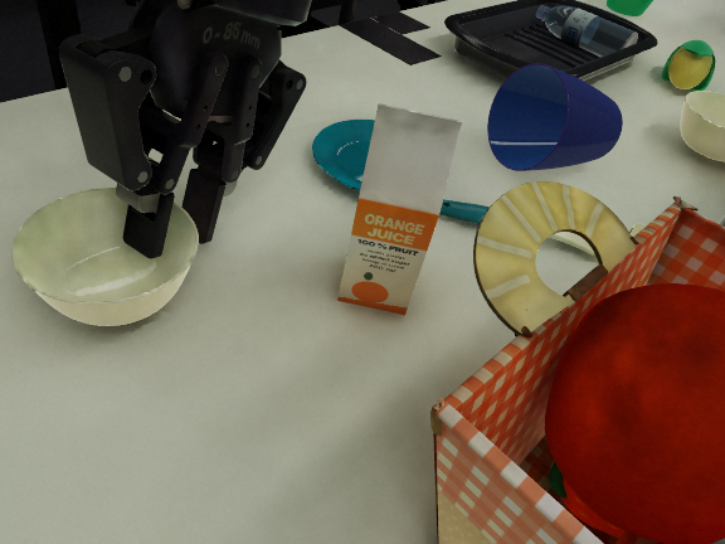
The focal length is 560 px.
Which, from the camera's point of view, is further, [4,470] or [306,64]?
[306,64]

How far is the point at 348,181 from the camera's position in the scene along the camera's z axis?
15.03 inches

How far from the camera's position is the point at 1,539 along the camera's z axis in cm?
19.6

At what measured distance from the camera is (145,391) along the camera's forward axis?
0.818 ft

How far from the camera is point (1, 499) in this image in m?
0.206

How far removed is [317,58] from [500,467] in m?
0.471

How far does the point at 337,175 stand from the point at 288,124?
8.3cm

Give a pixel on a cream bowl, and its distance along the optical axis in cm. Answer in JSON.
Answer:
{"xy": [709, 129], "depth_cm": 48.1}

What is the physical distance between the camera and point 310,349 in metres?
0.283

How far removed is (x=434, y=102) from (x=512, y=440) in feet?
1.187

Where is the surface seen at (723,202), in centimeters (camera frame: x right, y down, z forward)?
(28.8, -5.6, 46.3)

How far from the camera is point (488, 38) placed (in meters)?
0.635

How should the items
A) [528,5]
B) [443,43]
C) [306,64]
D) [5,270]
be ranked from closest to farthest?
[5,270]
[306,64]
[443,43]
[528,5]

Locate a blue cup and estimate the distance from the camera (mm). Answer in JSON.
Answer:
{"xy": [544, 129], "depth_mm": 475}

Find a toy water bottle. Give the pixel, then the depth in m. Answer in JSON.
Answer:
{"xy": [579, 27], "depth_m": 0.640}

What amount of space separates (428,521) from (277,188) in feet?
0.757

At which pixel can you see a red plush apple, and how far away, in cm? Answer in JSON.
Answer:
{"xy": [646, 446], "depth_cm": 17.0}

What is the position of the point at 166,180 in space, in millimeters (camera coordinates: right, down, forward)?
(-90, -42, 253)

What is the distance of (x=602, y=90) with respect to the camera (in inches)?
23.21

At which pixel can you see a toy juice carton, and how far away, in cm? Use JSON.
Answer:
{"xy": [383, 263], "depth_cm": 28.7}

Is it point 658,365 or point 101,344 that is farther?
point 101,344

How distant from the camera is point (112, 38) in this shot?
211mm
